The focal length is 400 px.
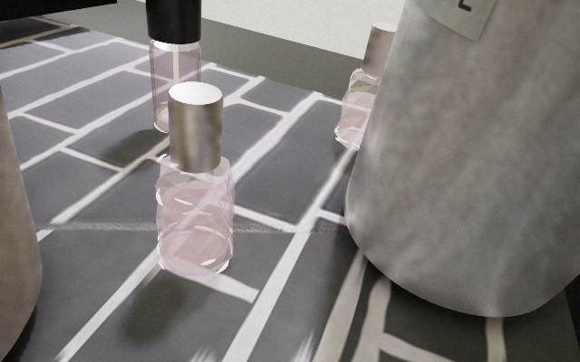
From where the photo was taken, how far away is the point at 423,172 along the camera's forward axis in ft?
0.39

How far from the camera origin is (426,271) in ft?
0.45

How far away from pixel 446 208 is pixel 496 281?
3.1 centimetres

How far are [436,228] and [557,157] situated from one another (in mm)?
40

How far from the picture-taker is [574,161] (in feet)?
0.31

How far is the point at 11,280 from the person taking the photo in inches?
3.93

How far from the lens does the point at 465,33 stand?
3.76 inches

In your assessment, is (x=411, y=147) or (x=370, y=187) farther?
(x=370, y=187)

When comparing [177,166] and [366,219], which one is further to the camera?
[366,219]

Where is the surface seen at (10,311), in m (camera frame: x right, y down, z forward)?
(-0.070, 0.033, 0.102)

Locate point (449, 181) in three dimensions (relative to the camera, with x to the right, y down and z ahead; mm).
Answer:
(45, 0, 115)

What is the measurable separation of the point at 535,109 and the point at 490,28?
0.02 metres

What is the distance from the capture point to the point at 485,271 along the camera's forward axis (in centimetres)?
12.6

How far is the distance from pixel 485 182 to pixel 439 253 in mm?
32

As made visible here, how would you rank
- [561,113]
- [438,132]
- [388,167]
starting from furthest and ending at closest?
[388,167] > [438,132] > [561,113]

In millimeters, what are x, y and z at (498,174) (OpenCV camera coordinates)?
(54, -2, 105)

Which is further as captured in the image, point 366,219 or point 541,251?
point 366,219

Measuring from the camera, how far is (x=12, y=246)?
0.323 ft

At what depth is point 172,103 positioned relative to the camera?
109 mm

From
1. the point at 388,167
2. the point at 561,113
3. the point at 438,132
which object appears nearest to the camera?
the point at 561,113

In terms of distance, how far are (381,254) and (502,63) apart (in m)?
0.08

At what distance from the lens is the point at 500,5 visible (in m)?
0.09

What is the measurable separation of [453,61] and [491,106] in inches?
0.57
